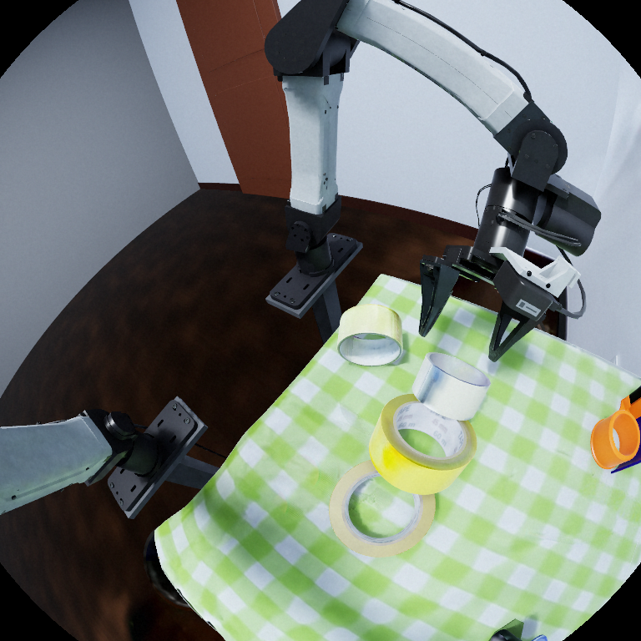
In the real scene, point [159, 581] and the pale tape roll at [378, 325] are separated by 85.5 centimeters, point to point.
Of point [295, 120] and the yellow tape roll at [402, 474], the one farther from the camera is point [295, 120].
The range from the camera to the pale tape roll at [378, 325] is 31.5 centimeters.
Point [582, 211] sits 17.5 centimeters from the camera.
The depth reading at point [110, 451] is 20.9 centimeters.
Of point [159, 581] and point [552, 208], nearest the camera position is point [552, 208].
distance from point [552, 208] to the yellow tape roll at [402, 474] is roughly 30.1 centimeters
